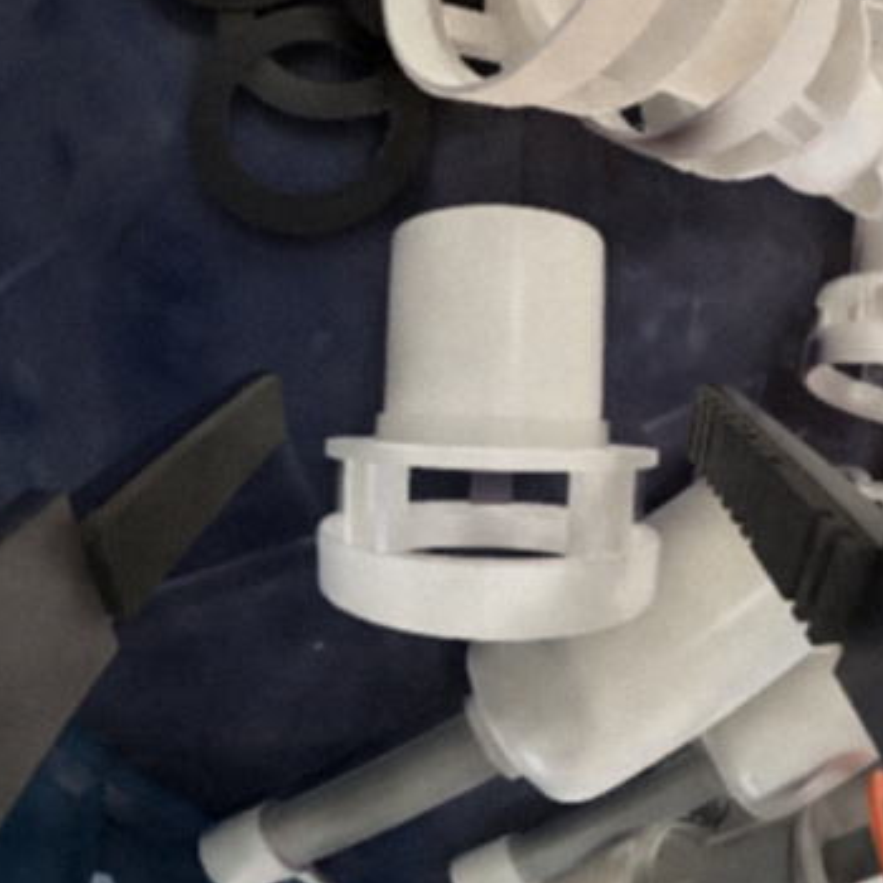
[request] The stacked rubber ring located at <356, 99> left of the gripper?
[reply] Yes
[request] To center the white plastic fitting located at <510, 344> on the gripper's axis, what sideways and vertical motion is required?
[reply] Right 4 mm / up 7 mm
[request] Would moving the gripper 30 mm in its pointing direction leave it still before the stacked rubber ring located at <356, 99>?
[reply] Yes
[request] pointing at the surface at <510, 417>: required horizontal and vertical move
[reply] Right 5 mm / down 6 mm
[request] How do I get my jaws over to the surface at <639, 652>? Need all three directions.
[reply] Right 42 mm / down 77 mm / forward 24 mm
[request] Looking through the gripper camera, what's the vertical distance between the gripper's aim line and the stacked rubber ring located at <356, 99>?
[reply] Up 67 mm
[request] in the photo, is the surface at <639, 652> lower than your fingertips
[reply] Yes
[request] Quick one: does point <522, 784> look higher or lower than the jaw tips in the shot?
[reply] Lower
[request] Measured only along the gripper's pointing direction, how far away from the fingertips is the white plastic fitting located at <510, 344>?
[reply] 19 mm
